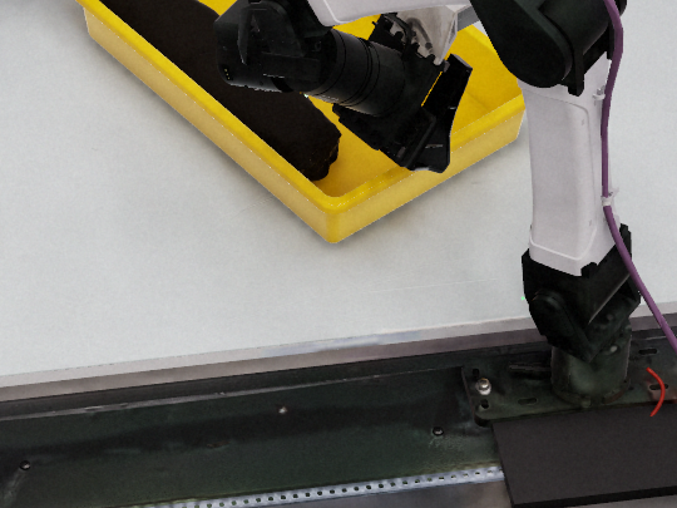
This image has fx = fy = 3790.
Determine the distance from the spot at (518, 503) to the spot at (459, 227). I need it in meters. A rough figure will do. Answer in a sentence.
Measured point to point, the spot at (518, 503) and the spot at (459, 227) are 0.3 meters apart.
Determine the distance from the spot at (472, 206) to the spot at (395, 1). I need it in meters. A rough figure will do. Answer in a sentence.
Measured point to point, the spot at (472, 206) and the spot at (395, 1) are 0.4 meters apart.
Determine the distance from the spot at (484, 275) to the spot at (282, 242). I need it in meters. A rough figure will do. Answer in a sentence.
Measured point to point, the spot at (484, 275) and the spot at (282, 242) are 0.2 meters apart.
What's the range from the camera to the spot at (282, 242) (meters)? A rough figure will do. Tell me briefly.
The spot at (282, 242) is at a depth of 3.2 meters.
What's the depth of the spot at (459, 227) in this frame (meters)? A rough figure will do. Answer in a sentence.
Relative to the camera, the spot at (459, 227) sits at a depth of 3.3 meters.
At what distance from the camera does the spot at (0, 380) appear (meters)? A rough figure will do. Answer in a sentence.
The distance between the camera and the spot at (0, 380) comes out to 3.1 meters.
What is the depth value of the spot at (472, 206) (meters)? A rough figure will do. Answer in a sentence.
The image puts the spot at (472, 206) at a depth of 3.3 meters.
